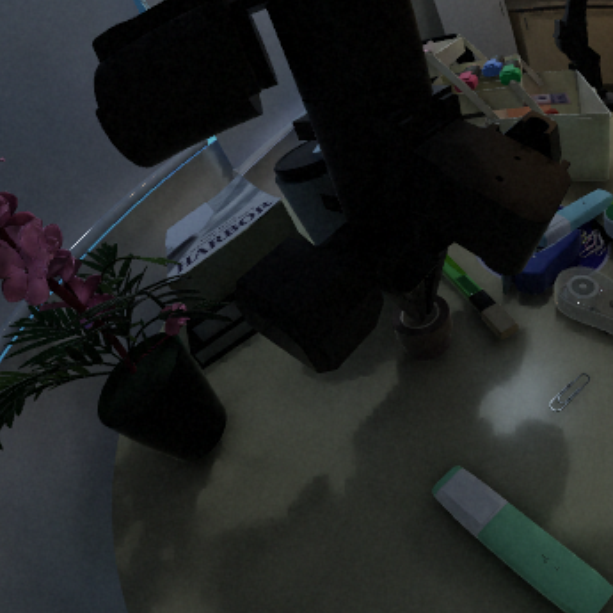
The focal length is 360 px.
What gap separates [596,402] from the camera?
15.8cm

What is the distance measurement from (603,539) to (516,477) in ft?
0.204

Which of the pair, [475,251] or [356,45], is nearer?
[356,45]

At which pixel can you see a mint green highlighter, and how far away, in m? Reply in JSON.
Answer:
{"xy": [533, 560], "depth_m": 0.110}

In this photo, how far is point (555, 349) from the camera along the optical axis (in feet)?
0.648

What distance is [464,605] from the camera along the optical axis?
120 mm

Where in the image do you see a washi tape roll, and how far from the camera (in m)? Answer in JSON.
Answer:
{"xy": [441, 322], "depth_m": 0.222}

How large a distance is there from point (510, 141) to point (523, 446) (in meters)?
0.160

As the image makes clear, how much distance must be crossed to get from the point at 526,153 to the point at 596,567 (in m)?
0.195

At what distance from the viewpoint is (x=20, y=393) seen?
0.470ft

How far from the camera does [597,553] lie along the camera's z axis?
0.103m

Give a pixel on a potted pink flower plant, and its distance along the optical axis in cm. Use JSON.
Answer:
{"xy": [175, 391], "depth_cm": 22.8}

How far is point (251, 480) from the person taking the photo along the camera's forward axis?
233 millimetres

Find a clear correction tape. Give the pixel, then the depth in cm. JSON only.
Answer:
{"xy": [587, 288], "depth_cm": 19.4}

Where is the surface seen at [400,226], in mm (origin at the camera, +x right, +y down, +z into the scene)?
(39, -34, 145)

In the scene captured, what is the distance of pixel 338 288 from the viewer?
5.30 inches

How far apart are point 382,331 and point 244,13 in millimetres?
238

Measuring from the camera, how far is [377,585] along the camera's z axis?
0.147 meters

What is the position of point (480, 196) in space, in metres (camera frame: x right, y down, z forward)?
(0.059, -0.038, 0.109)

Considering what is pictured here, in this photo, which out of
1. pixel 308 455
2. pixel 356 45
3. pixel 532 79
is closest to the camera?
pixel 356 45

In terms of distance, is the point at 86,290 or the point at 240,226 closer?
the point at 86,290
